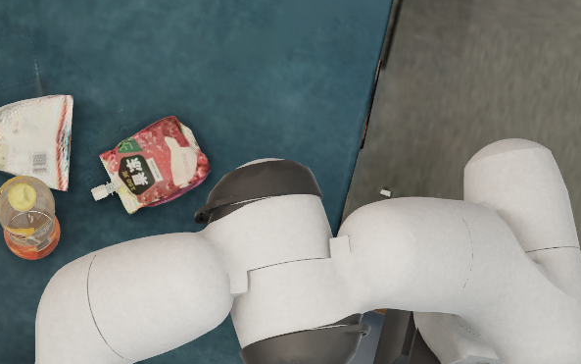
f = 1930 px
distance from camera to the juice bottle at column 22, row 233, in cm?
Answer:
216 centimetres
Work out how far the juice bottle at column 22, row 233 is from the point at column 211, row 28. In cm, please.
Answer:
40 centimetres
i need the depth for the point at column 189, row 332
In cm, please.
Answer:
174 centimetres
